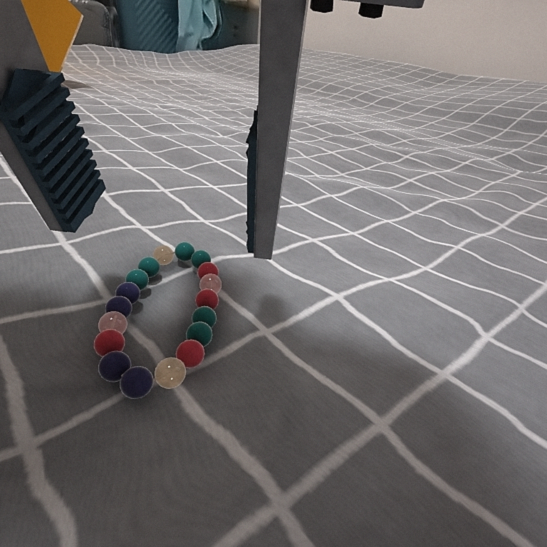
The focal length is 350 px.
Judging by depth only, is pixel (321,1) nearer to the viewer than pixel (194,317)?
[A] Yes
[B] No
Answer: A
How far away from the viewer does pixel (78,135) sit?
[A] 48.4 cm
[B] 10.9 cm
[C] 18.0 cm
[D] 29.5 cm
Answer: B
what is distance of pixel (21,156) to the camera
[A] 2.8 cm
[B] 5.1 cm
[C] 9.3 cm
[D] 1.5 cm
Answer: C
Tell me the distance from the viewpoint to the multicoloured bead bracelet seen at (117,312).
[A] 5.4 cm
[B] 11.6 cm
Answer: B
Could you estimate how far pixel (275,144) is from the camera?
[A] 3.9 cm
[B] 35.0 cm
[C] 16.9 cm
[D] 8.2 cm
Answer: D
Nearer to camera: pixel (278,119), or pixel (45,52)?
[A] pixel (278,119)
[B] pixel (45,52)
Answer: A
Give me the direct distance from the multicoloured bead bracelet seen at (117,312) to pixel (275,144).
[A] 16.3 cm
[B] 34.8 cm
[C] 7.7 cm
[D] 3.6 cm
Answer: C
